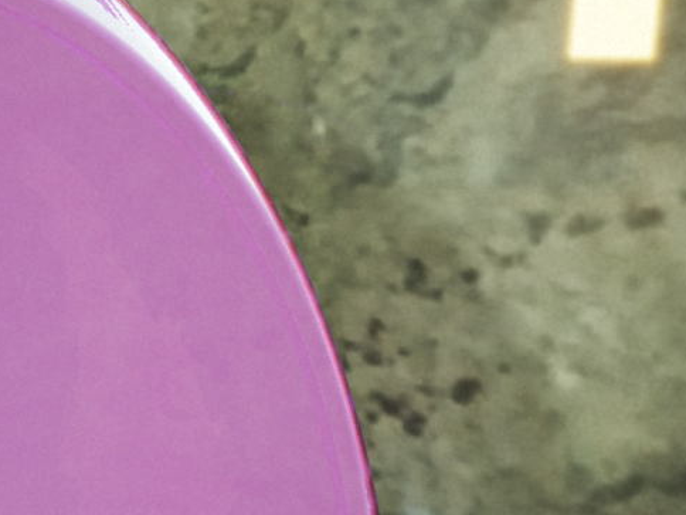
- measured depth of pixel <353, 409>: 9.3 centimetres
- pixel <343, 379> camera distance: 9.3 centimetres
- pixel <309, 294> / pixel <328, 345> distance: 0.5 centimetres
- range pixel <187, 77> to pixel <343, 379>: 3.4 centimetres
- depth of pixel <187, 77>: 10.0 centimetres
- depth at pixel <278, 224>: 9.6 centimetres
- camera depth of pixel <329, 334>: 9.4 centimetres
